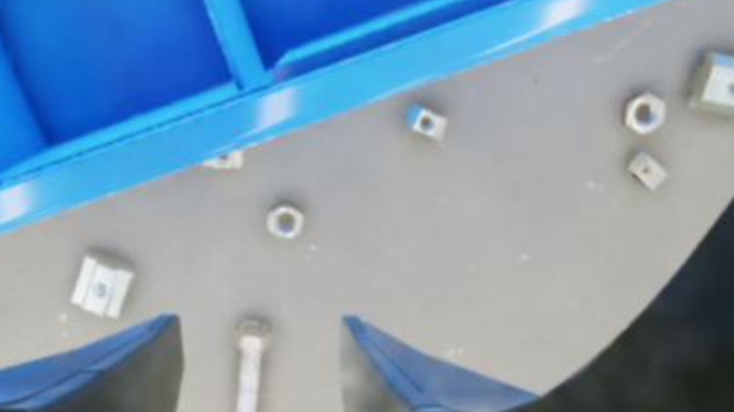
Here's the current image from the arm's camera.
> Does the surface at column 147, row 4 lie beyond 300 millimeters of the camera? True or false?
false
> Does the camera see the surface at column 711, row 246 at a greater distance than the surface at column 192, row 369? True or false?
false
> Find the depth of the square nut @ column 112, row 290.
about 259 millimeters
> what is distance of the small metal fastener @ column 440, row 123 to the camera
about 250 millimeters
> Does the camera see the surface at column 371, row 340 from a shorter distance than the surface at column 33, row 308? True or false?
true
